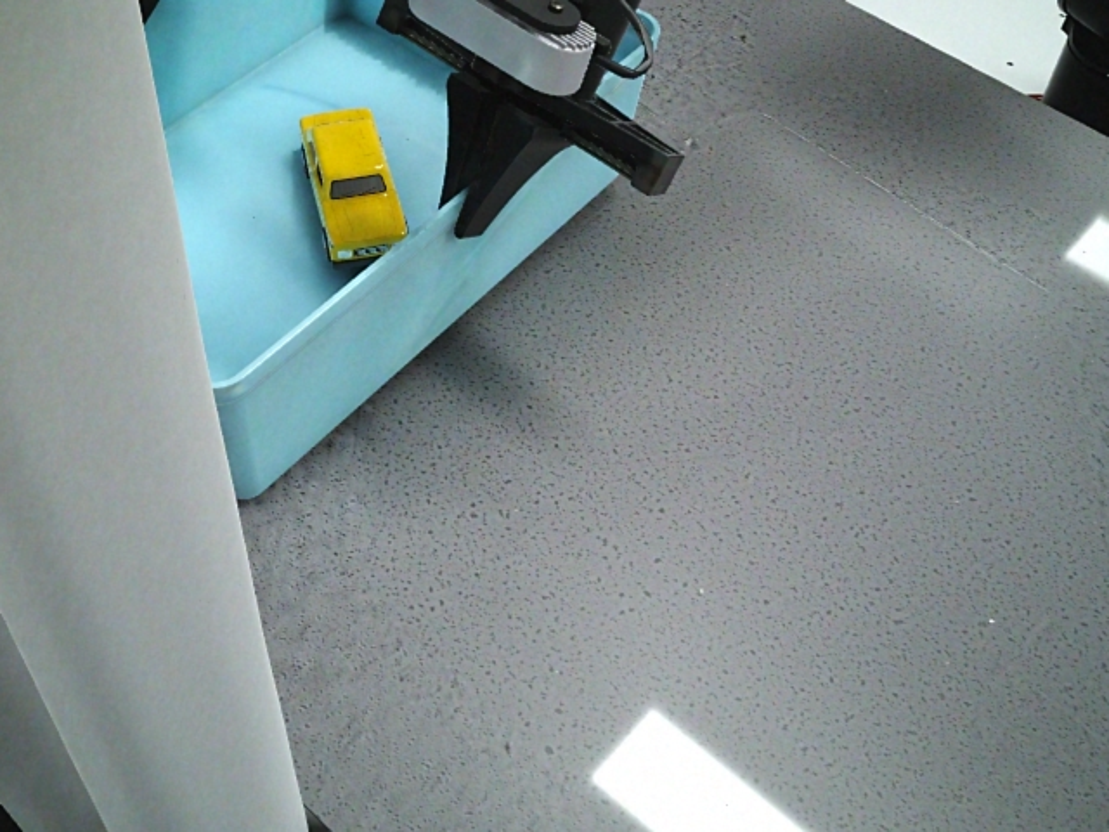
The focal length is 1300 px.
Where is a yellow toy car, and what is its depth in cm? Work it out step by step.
Location: (349, 234)
Edges: (315, 196), (391, 176)
Size in the image = √((391 - 315)² + (196 - 176)²) = 79 px
Physical size ≈ 4.1 cm
Distance from the camera = focal length · physical size / size in the image = 1300 · 4.1 / 79 = 67.5 cm
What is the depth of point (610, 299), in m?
0.697
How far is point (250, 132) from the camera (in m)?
0.743
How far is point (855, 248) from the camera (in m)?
0.735
